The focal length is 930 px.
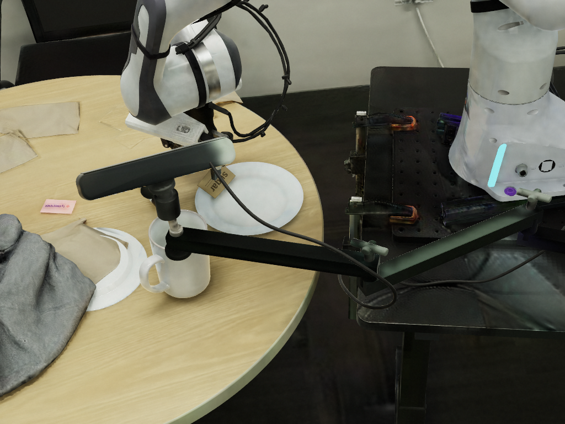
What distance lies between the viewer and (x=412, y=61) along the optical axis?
113.71 inches

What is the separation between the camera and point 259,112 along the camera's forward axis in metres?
2.96

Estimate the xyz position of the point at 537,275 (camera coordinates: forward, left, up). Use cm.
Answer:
(127.8, -34.8, -8.6)

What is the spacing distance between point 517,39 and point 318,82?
67.79 inches

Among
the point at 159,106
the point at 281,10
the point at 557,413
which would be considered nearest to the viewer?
the point at 159,106

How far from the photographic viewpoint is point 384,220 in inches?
53.94

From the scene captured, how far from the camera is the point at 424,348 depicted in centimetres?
164.8

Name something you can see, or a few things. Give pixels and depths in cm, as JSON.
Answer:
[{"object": "pink sweetener packet", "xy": [60, 203], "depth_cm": 165.0}, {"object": "brown napkin", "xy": [51, 122], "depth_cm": 182.7}]

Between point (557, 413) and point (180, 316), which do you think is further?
point (557, 413)

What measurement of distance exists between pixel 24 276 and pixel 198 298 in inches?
10.65

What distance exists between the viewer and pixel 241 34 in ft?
9.06

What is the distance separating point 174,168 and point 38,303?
1.739 ft

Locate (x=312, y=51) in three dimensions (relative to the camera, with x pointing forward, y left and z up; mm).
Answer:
(2826, -89, 486)

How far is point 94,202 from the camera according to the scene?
1.66 m

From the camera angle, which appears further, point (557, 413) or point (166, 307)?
point (557, 413)

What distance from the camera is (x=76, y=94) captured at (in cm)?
189.4

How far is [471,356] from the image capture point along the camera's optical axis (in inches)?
89.50

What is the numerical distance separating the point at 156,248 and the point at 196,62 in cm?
28.4
